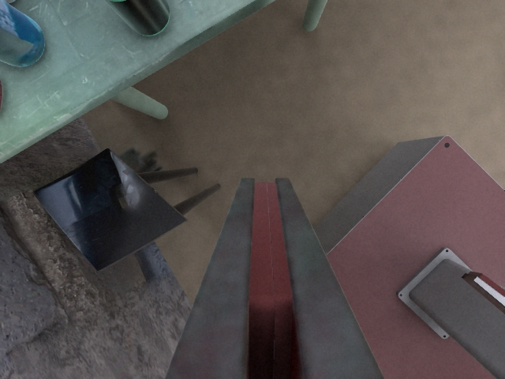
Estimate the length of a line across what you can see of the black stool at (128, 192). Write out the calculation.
Actual size ≈ 16.5 cm
Endpoints: (103, 150), (156, 240)
Size in pixels = √((156 − 103)² + (240 − 150)²) = 104 px
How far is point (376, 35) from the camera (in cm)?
101.1
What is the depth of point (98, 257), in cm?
39.0
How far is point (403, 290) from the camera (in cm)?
77.1
